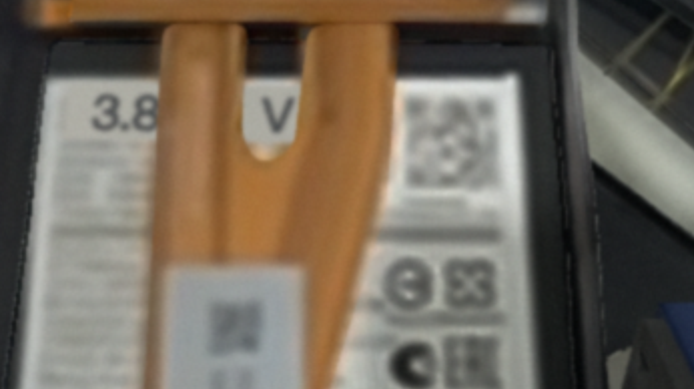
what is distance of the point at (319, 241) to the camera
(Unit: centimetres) 10cm
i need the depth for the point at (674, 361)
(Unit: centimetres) 8cm
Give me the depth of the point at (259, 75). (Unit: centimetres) 10cm
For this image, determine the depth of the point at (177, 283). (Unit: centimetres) 9cm
